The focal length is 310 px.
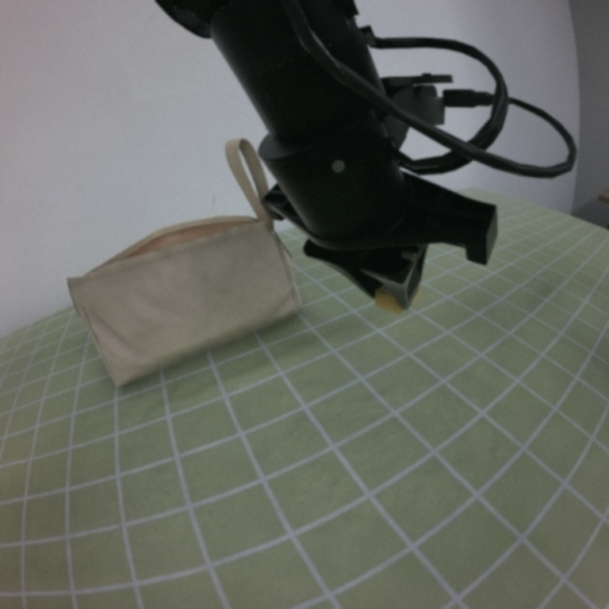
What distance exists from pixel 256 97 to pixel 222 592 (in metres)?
0.226

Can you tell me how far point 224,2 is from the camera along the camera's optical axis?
6.7 centimetres

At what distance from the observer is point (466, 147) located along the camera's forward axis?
7.3cm

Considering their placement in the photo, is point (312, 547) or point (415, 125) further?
point (312, 547)

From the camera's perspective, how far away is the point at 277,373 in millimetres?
239

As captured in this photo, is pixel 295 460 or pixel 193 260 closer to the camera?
pixel 295 460

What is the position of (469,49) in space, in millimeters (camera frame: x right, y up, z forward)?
(63, 97, 76)

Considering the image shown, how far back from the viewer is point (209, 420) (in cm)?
20.2

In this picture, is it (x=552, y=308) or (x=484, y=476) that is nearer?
(x=484, y=476)

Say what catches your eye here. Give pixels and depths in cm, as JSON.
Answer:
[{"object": "beige pencil case", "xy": [201, 289], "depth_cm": 22.0}]

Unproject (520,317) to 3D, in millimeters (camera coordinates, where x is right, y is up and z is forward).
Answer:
(218, -13, 256)

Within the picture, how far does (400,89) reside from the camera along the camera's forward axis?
0.440ft

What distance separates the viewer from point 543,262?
34.8 centimetres

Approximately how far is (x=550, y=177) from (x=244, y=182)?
23.1 cm

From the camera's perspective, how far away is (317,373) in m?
0.233

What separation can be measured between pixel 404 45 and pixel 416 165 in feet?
0.209

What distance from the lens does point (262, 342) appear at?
0.901ft

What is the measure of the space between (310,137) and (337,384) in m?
0.170
